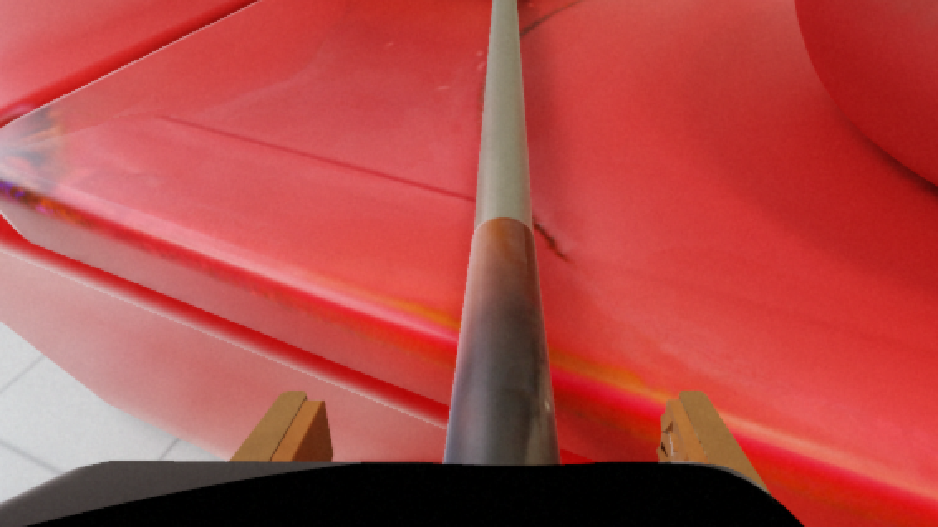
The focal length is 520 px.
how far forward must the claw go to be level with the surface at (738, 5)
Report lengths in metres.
~0.373 metres
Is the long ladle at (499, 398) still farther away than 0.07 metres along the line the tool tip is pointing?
No
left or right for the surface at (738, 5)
Right
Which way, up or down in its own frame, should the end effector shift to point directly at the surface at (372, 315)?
Down
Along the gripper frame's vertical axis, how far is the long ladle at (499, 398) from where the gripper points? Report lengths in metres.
0.025 metres down
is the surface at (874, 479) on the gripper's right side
Yes
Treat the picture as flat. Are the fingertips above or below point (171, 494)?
Above
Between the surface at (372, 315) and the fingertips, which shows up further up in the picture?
The surface at (372, 315)
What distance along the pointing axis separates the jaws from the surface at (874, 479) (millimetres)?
~45 millimetres
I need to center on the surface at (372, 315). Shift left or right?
Left
